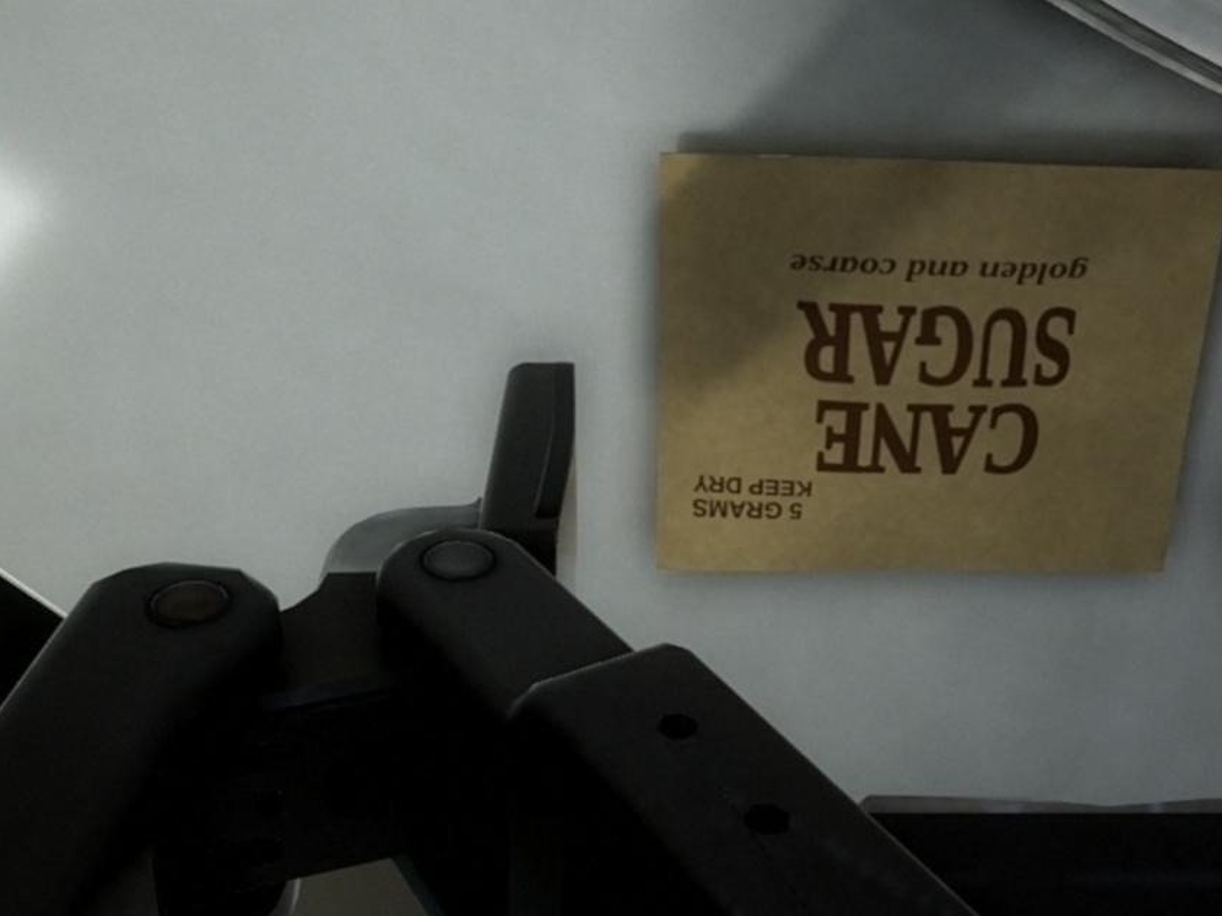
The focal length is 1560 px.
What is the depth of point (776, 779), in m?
0.086
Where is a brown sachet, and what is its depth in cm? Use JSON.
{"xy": [786, 379], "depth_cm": 17.3}
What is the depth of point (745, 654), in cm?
19.2
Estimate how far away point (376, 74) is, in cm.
16.7
